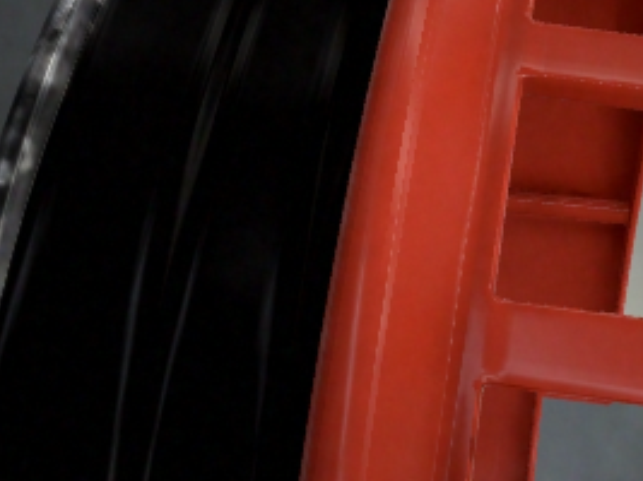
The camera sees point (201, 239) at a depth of 7.7 centimetres.
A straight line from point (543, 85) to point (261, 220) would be 3.1 centimetres long.
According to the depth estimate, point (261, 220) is 7.7 centimetres from the camera.
